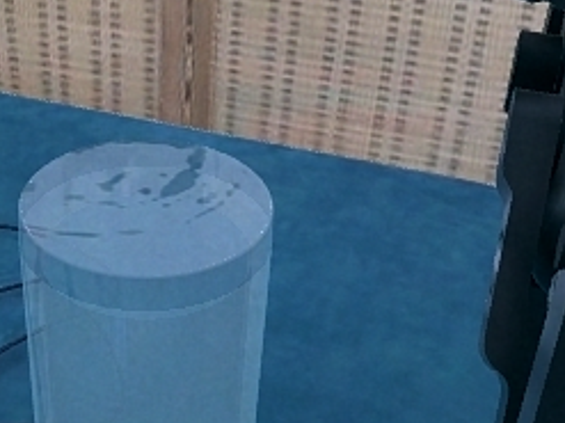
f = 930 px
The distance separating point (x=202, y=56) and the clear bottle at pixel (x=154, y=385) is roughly 800 mm.
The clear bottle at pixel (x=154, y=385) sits 232 mm from the camera.
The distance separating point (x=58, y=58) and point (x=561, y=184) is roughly 967 mm.
